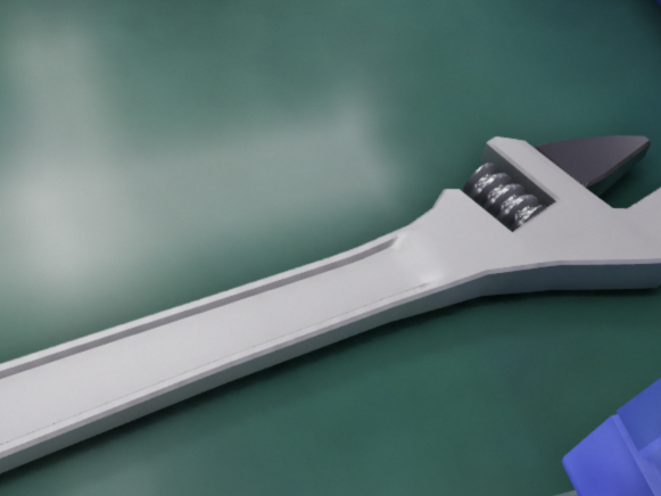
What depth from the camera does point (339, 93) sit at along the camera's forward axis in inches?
16.81

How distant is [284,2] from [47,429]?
222mm

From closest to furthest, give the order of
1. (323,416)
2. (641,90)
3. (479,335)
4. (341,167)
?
(323,416) < (479,335) < (341,167) < (641,90)

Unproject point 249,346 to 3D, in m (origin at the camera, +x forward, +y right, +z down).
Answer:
(0.332, -0.024, 0.029)

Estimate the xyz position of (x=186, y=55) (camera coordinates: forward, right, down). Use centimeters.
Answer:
(43.1, -5.5, -7.3)

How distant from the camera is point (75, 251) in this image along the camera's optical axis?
364 mm

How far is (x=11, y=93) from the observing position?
407mm

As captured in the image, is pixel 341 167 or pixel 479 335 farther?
pixel 341 167

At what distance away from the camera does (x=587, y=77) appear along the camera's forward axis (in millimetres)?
451

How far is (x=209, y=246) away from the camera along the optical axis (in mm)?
371

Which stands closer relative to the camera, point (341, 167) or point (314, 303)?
point (314, 303)

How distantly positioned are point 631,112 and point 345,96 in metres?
0.12

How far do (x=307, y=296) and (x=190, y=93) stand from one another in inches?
4.35

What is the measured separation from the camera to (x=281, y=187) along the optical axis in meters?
0.39

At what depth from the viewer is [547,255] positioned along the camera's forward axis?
0.36 m

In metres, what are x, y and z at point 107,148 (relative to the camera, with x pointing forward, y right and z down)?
(0.395, -0.077, -0.034)

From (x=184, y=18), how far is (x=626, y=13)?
0.19 meters

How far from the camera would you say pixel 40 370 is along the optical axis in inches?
12.61

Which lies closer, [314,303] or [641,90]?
[314,303]

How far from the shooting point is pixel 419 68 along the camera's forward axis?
0.44 meters

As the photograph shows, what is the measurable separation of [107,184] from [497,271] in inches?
5.33

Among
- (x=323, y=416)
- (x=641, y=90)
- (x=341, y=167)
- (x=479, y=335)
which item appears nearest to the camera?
(x=323, y=416)
